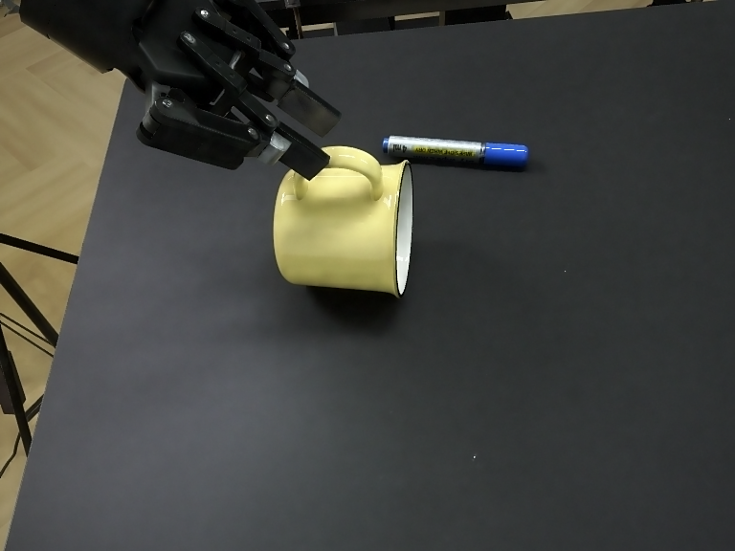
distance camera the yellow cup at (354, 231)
16.1 in
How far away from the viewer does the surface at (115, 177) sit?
22.4 in
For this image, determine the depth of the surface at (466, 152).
21.4 in
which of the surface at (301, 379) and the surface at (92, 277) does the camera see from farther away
the surface at (92, 277)
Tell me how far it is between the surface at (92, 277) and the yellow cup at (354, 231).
9.0 in
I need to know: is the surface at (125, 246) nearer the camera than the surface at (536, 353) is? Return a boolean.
false
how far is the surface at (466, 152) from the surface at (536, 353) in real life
7.7 in
